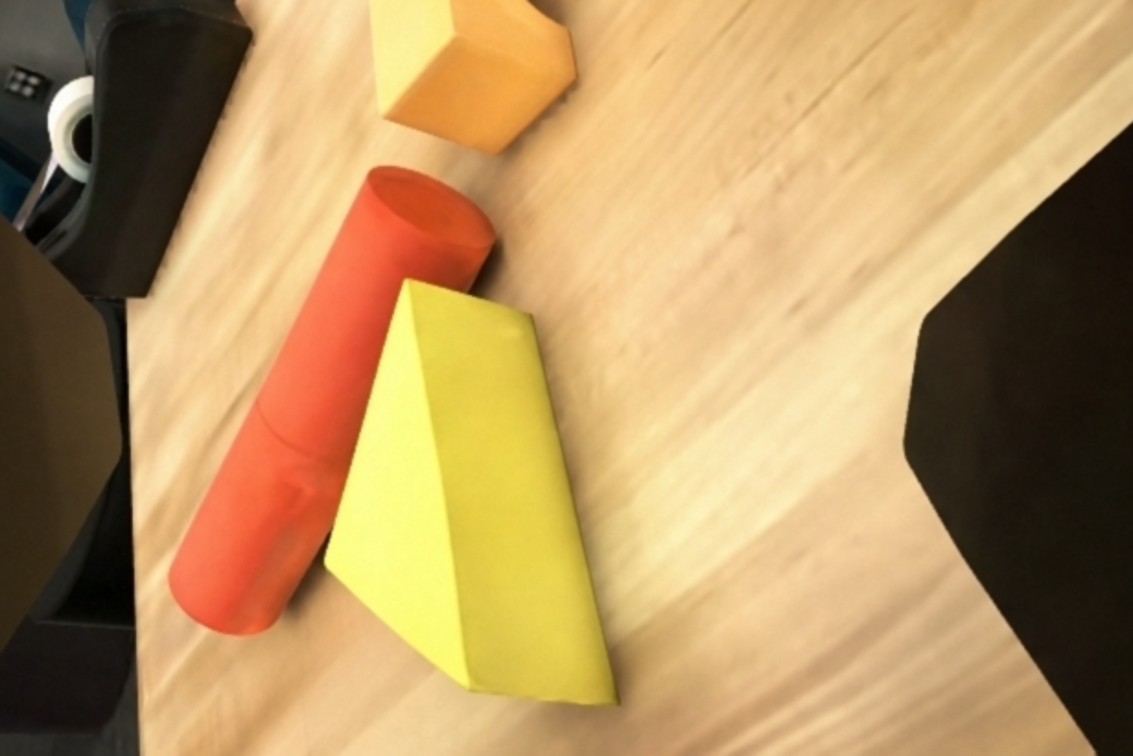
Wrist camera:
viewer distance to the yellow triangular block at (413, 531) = 27.3 centimetres.
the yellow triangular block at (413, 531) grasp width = 5.9 centimetres.
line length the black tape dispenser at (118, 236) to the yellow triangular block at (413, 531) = 34.8 centimetres.
